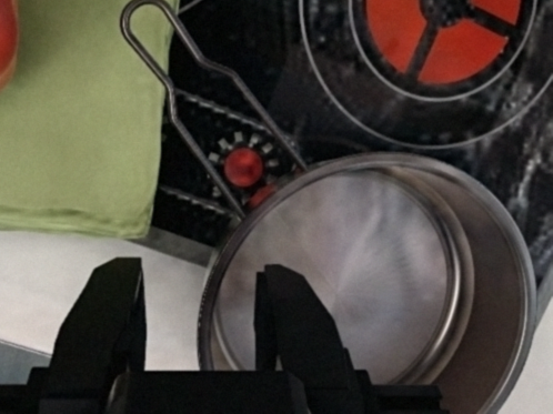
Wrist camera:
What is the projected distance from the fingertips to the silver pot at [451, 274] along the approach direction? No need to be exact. It's 3 cm.
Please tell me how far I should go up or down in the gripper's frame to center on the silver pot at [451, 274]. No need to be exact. Go 2 cm down.
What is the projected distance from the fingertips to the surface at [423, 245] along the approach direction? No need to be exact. It's 3 cm.
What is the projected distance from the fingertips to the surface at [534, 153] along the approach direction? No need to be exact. It's 5 cm.
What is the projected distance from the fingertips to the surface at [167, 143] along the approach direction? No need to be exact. It's 3 cm.
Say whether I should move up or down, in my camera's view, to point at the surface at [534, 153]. It's up.
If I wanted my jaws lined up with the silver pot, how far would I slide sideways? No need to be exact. Approximately 8 cm right.
